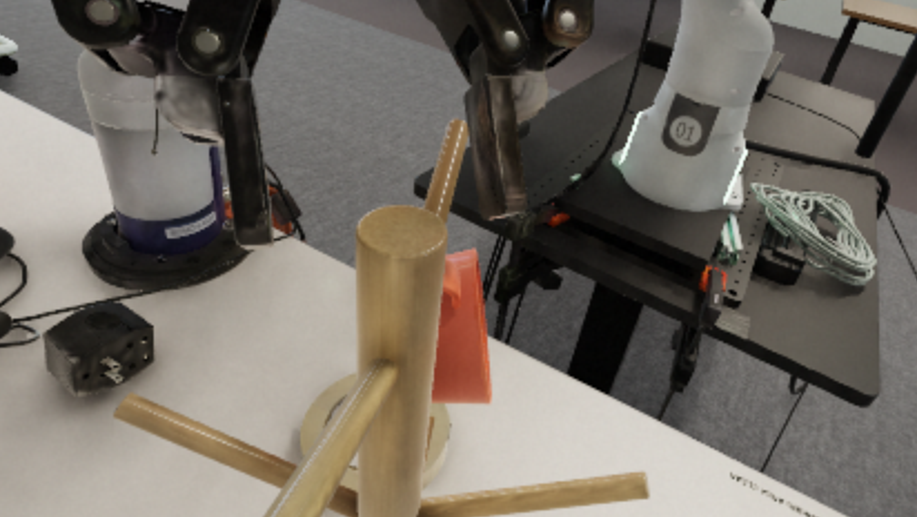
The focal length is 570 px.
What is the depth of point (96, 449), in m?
0.43
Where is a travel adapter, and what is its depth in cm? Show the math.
Pixel: (74, 344)
Edges: (84, 309), (115, 387)
Size in pixels = √((115 - 84)² + (387 - 309)²) = 84 px
True size ≈ 6.9 cm
Distance from the camera = focal length × true size / size in pixels = 570 × 6.9 / 84 = 46.8 cm
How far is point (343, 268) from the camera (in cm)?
64.3
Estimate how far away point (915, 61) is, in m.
1.04
